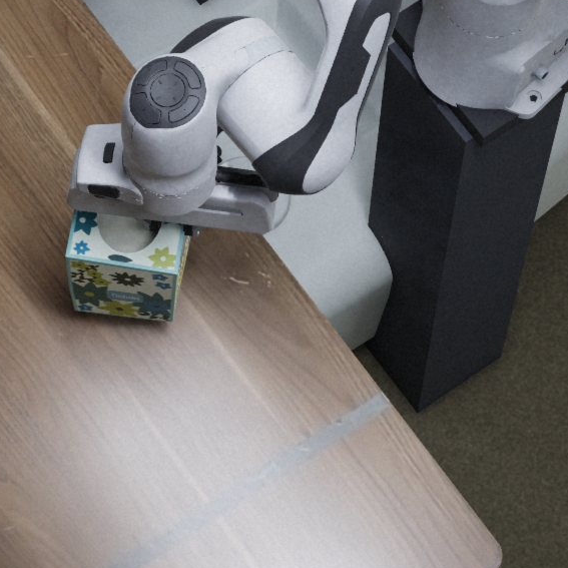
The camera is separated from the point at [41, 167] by 306 centimeters.
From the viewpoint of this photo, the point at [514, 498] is 383 centimeters away.
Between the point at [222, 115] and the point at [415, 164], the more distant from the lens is the point at [415, 164].
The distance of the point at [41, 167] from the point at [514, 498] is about 103 centimeters.
